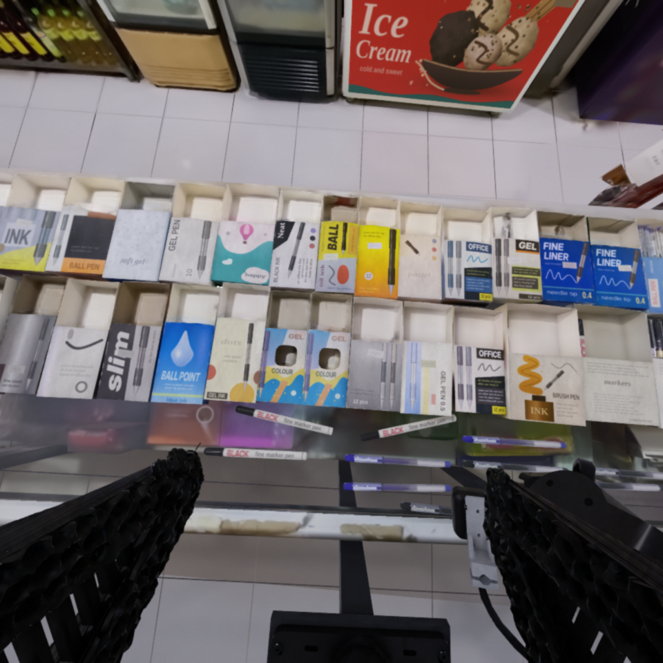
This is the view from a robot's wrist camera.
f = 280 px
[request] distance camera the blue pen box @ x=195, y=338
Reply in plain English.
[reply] Approximately 381mm.
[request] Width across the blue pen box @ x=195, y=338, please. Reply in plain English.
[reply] About 65mm.
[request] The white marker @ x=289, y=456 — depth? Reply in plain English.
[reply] 367mm from the camera.
